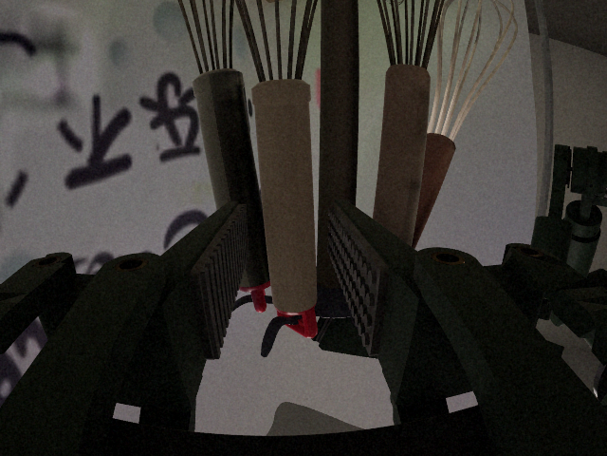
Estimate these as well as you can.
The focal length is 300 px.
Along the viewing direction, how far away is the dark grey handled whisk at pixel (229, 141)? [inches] 4.8 inches
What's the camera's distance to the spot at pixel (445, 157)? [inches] 5.7 inches
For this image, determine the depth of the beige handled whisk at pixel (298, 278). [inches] 4.9 inches
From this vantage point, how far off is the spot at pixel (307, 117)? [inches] 4.2 inches
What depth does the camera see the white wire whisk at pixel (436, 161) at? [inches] 5.7 inches
